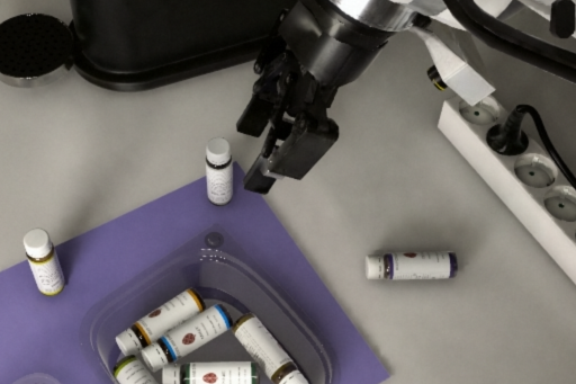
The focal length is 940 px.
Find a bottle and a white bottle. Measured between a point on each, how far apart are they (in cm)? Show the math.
Bottle: at (214, 328), depth ≈ 78.2 cm
White bottle: at (126, 373), depth ≈ 75.5 cm
Offset across the image ≈ 7.7 cm
Depth offset = 78.2 - 75.5 = 2.7 cm
Distance = √(offset across the image² + depth offset²) = √(7.7² + 2.7²) = 8.2 cm
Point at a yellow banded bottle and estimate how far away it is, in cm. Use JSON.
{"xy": [46, 275], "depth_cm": 79.3}
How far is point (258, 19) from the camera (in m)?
0.96
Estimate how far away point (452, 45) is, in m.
0.65
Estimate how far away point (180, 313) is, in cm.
78.7
